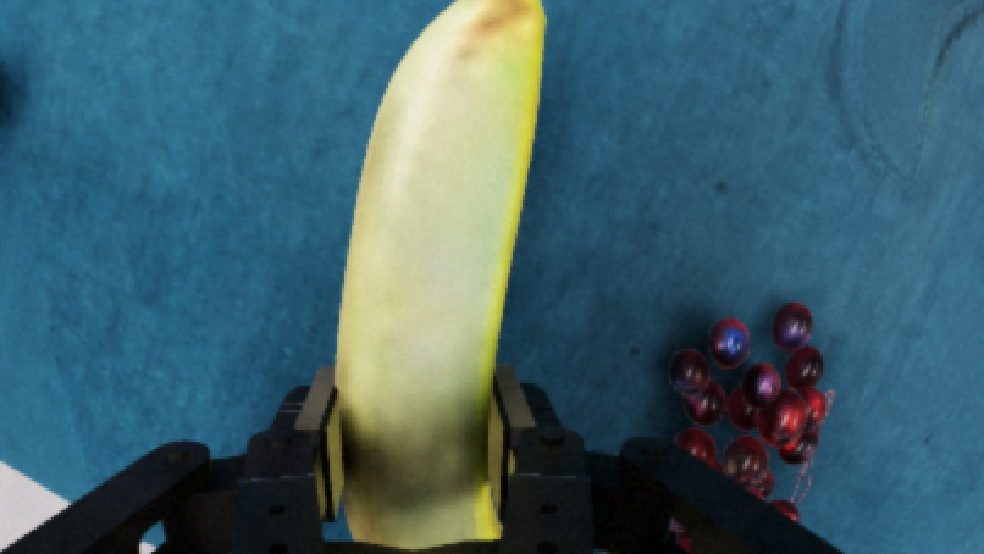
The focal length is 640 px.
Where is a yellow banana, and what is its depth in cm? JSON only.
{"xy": [462, 159], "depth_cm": 11.7}
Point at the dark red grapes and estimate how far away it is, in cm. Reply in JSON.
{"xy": [787, 413], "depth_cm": 20.5}
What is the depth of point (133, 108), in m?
0.205
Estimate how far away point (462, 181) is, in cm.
11.8
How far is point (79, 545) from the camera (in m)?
0.081
